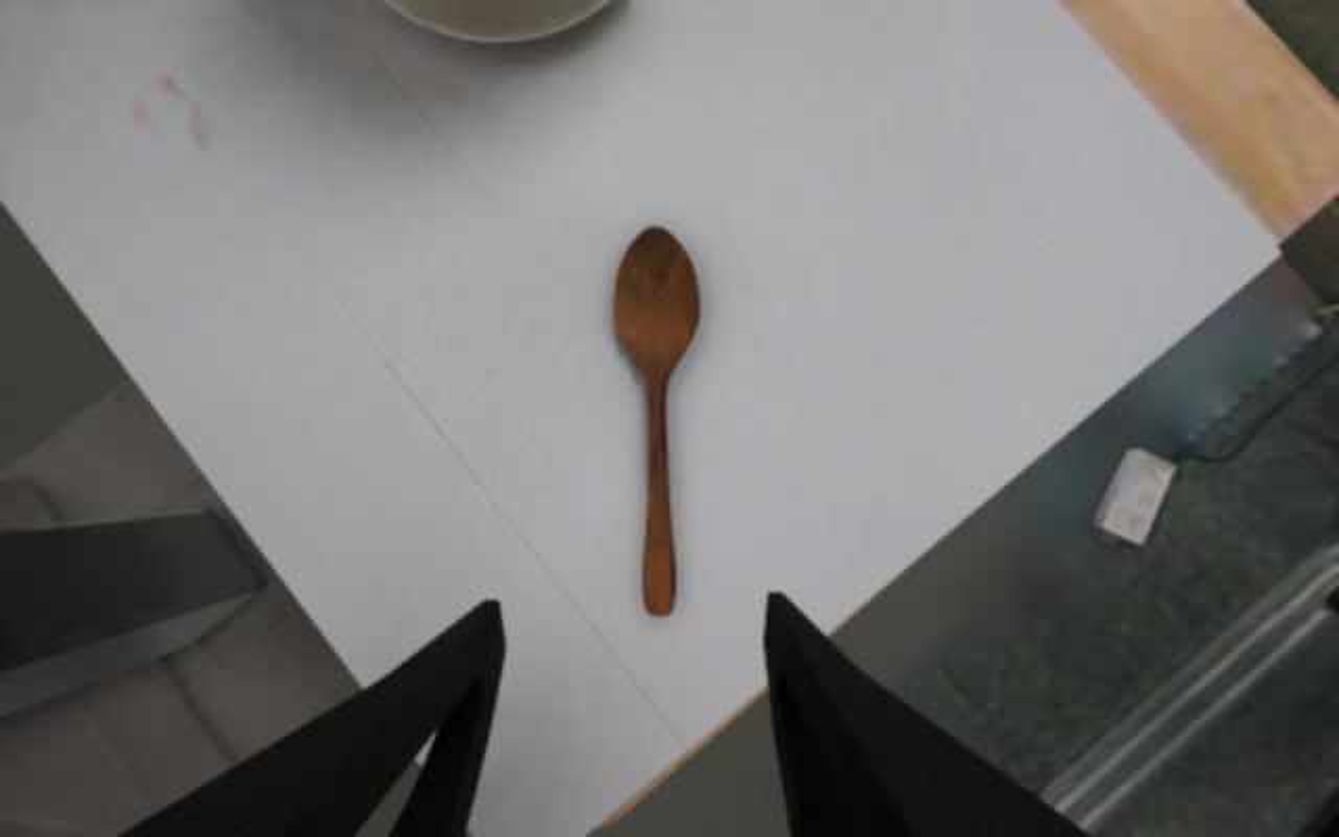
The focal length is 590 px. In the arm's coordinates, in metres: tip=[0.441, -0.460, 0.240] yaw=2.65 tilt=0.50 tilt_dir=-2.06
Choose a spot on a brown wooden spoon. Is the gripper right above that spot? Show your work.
Brown wooden spoon: at (647, 314)
Going straight down, the gripper lands at: (653, 529)
Gap right in the image: about -0.003 m
Gap up in the image: about 0.106 m
Image right, in the arm's axes = (cos(yaw), sin(yaw)) = (cos(2.65), sin(2.65)) = (-0.882, 0.472)
Image up, in the arm's axes = (-sin(yaw), cos(yaw)) = (-0.472, -0.882)
Move = gap right * image right + gap up * image up = -0.003 * (-0.882, 0.472) + 0.106 * (-0.472, -0.882) = (-0.047, -0.095) m
Target = tip + move = (0.441, -0.460) + (-0.047, -0.095) = (0.394, -0.555) m
Length of the move = sqrt((-0.047)^2 + (-0.095)^2) = 0.106 m
Lined up (within 0.02 m)? 0.106 >= 0.02, so no
